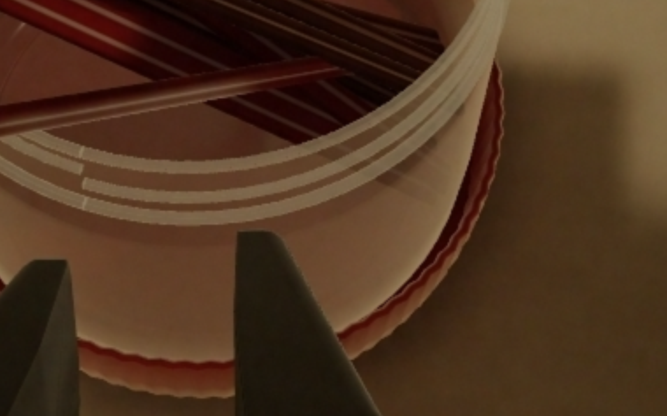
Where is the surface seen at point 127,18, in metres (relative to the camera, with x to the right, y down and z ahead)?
(-0.028, -0.026, 0.221)

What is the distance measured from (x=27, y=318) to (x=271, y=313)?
18mm

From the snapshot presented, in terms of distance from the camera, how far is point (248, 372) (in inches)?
3.74

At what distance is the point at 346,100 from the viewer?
24.4 centimetres

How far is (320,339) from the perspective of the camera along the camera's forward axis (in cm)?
10.0

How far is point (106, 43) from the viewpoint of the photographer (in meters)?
0.216

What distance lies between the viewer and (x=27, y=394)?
4.02 inches

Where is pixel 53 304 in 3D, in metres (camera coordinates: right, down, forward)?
(-0.020, 0.007, 0.113)

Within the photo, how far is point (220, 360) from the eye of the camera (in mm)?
227

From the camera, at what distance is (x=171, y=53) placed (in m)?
0.224

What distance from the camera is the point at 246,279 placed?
0.110m

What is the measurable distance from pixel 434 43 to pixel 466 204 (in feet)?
0.086

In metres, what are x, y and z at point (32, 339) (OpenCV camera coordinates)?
(-0.020, 0.009, 0.106)

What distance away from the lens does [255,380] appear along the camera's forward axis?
9.4cm
